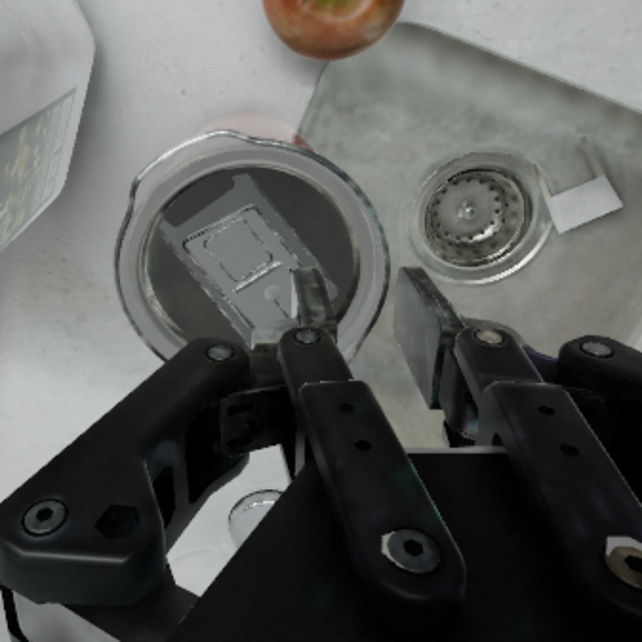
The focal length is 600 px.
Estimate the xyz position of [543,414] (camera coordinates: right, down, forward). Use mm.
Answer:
(32, 13, 102)

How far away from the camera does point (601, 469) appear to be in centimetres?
9.2

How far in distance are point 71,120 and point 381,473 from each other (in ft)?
0.808

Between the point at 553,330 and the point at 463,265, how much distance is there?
101mm

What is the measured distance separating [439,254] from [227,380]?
1.463 feet

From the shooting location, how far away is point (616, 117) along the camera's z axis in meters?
0.475

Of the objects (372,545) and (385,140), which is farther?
(385,140)

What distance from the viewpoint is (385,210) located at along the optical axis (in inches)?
19.82

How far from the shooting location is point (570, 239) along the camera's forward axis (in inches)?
21.07

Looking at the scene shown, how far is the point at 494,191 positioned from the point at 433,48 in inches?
5.81

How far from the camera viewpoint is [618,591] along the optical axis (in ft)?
0.250

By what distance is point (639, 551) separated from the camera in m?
0.080

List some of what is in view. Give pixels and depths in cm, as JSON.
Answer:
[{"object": "sink drain strainer", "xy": [471, 199], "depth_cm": 53.9}]

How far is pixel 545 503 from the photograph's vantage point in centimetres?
8.8

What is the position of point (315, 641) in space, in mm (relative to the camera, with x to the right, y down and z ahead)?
(-2, 35, 73)

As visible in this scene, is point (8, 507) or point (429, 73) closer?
point (8, 507)

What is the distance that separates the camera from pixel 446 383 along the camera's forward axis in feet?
0.460

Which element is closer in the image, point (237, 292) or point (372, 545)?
point (372, 545)
